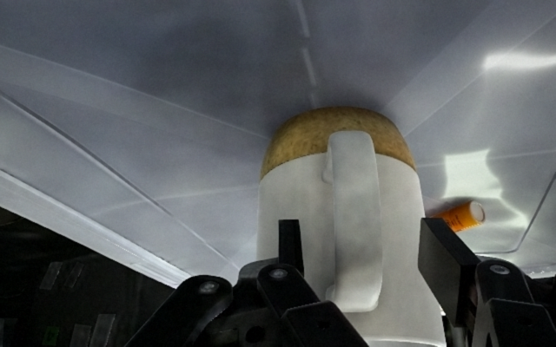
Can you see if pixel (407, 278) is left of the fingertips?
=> Nope.
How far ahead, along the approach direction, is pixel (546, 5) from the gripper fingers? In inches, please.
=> Approximately 1.1 in.
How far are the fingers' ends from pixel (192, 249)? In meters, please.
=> Approximately 0.292 m.
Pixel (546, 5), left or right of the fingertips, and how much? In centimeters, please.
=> Right by 7.3 cm.
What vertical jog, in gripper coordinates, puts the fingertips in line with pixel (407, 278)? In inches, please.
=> Down by 0.9 in.
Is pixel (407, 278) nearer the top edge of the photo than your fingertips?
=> Nope.
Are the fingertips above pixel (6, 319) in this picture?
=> Yep.
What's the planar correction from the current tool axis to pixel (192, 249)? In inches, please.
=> Left by 4.3 in, down by 4.9 in.
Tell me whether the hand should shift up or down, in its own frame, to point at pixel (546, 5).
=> Up.
